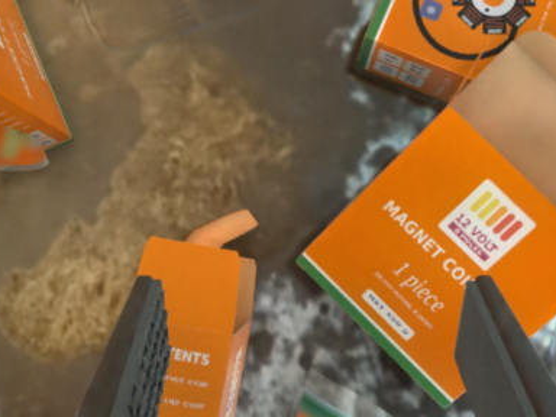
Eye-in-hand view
### I want to know how far the orange box at (481,183) is from the camera. In cm, please.
29.1

### what depth is point (504,7) at
In cm, please.
32.9

### From this vantage point, how far off is point (162,326), in cm?
15.2

### Please tell me the depth of point (191,251) as seen from the camera. In cm, please.
26.2

### Estimate the camera's range to point (15,9). In cm, please.
37.2

